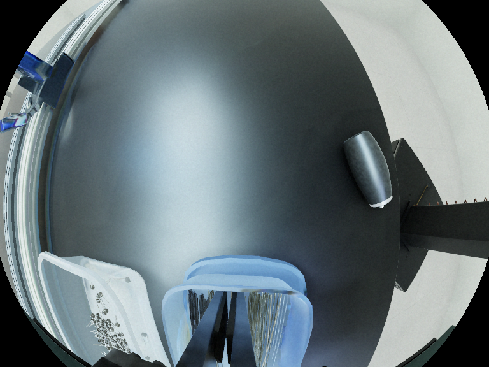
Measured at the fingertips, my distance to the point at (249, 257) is 3.5 cm.
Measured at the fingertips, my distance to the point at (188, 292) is 3.0 cm.
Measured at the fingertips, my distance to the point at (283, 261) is 4.4 cm.
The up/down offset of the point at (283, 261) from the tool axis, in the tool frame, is 2.9 cm up.
